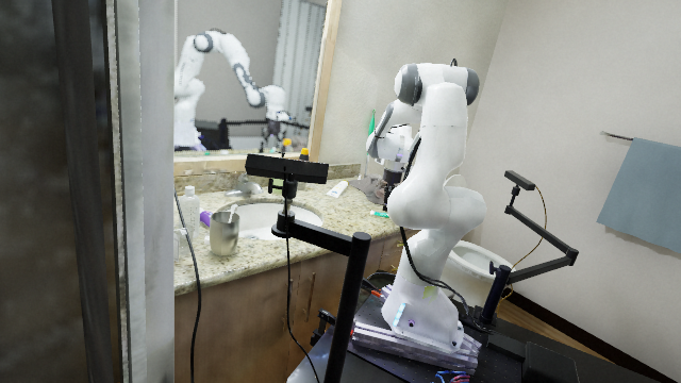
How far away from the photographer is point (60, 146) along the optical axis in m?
1.081

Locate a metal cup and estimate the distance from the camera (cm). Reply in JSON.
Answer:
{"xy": [220, 232], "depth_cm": 98.9}

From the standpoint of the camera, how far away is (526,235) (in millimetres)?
2447

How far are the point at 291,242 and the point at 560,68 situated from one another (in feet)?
6.739

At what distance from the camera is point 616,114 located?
2.008 m

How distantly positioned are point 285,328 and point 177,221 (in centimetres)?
50.5

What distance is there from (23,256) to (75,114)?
0.619 meters

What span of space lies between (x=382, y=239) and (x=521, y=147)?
1.522m

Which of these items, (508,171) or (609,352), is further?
(609,352)

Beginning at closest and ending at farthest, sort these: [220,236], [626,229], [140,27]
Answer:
[140,27] < [220,236] < [626,229]

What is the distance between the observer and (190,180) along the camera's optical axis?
1367 mm

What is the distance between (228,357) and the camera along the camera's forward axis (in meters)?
1.110

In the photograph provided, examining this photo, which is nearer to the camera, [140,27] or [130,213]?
[140,27]

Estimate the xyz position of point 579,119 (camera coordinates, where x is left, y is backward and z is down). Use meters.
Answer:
(-1.445, -2.144, -0.434)

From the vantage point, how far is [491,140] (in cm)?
256.1

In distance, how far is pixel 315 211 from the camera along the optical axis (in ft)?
4.831

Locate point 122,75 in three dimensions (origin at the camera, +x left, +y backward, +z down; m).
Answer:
(0.358, -0.584, -0.192)

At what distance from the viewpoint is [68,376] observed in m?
1.352

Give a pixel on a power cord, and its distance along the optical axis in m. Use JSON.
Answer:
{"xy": [184, 228], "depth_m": 0.959}
